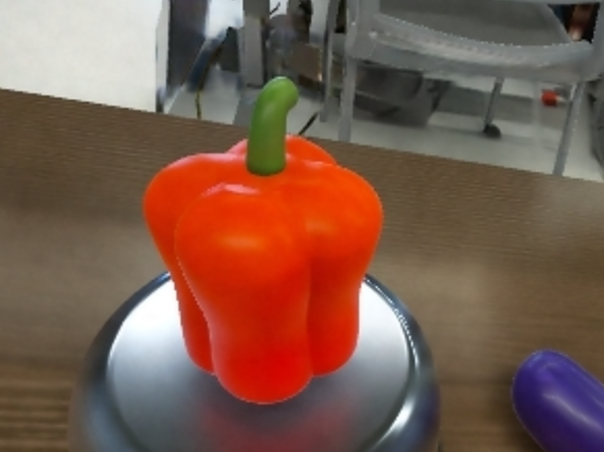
What is the direct line distance between the purple eggplant at [602, 444] and the spot at pixel [420, 146]? Tell me briefly.
=> Somewhere around 151.9 centimeters.
Which one is closer up, the guest chair at [430, 19] or the spot at pixel [129, 189]? Tell me briefly.
=> the spot at pixel [129, 189]
Depth estimate for the orange red bell pepper at [297, 245], please. Tell me briefly.
=> Somewhere near 11.2 centimeters.
Could you estimate how far the spot at pixel [420, 146] is from the camera? Tell me briefly.
=> Approximately 162.3 centimeters.
Report the depth value at the purple eggplant at [602, 444]. Tell me briefly.
=> 15.6 centimeters or so.
